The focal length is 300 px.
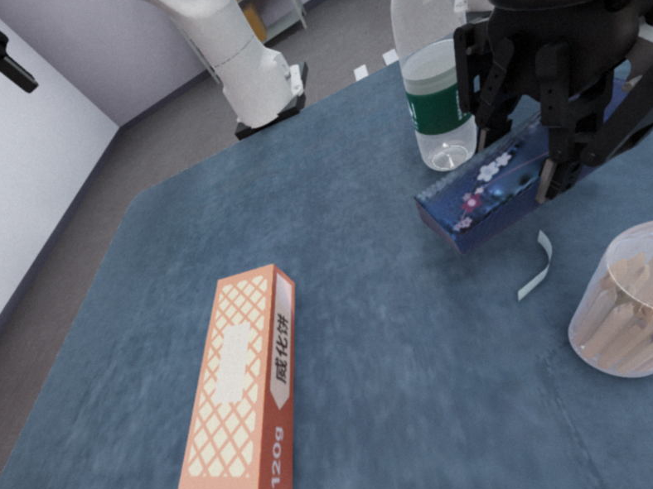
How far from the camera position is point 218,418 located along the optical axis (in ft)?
0.904

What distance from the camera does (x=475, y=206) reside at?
0.228 meters

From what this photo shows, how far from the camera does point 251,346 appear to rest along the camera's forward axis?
1.005 feet

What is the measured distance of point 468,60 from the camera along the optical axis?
0.230m

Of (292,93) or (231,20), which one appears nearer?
(231,20)

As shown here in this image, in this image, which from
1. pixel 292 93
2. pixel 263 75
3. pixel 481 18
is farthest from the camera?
pixel 292 93

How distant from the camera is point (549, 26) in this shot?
173 mm

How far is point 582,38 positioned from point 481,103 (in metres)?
0.075

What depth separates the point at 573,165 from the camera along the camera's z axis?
0.204 metres

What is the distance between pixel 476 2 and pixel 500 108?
432 millimetres

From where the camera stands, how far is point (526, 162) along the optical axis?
23.1cm

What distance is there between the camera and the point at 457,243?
0.746ft

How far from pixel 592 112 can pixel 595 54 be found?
0.039 m

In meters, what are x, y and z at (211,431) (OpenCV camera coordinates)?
(-0.112, 0.180, 0.270)

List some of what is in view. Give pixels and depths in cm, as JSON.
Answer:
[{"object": "dark blue box", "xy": [506, 198], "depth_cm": 22.1}]

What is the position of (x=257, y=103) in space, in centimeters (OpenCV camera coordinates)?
(-15.6, -30.7, 64.8)

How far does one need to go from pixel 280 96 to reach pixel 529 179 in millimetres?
574

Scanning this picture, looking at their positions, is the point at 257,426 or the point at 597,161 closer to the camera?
the point at 597,161
